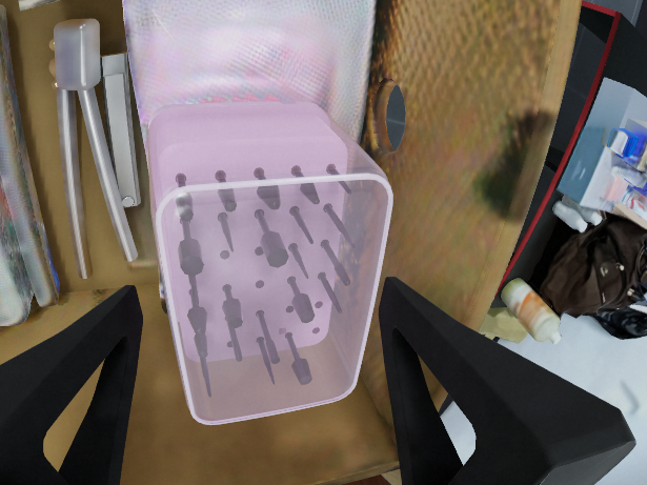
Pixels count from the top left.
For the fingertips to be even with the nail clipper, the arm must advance 5.3cm.
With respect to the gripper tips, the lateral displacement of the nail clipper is 5.3cm left.
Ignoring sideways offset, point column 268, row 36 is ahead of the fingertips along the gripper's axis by 3.7cm.
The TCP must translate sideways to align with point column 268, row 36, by 0.3cm right.
